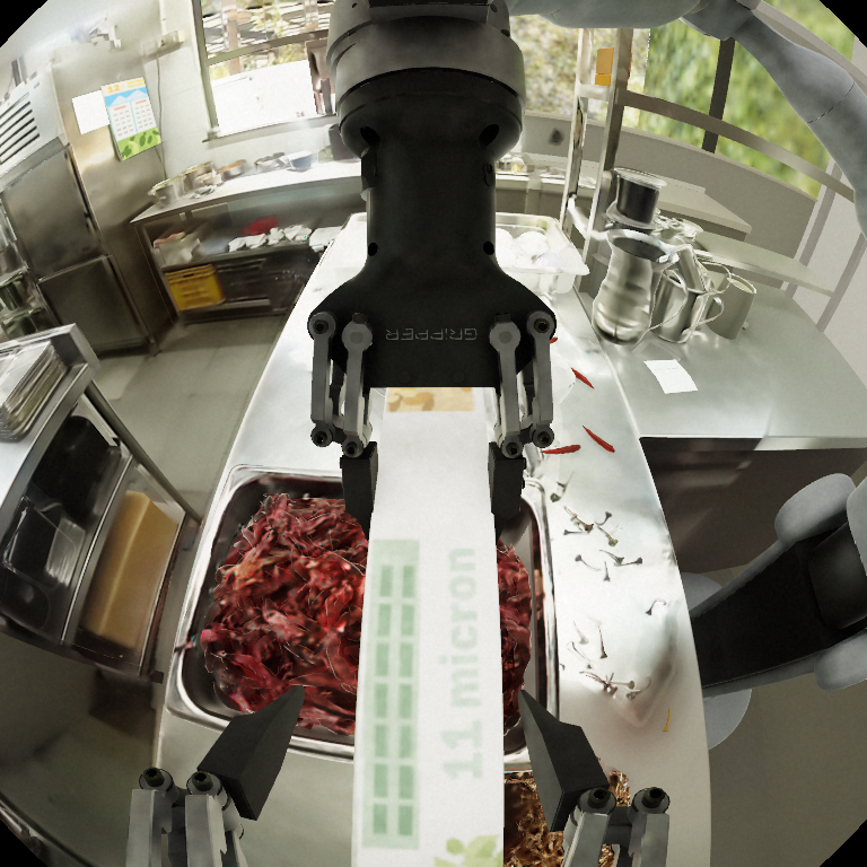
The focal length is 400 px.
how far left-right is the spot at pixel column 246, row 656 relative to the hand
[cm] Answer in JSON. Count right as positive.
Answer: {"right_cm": -14.7}
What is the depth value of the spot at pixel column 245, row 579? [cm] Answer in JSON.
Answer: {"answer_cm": 31.1}
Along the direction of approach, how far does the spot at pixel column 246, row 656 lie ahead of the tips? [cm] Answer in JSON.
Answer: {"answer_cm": 14.3}
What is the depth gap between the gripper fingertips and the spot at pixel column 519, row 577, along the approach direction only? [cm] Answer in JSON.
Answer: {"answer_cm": 19.5}
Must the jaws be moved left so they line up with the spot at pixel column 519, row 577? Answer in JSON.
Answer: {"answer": false}
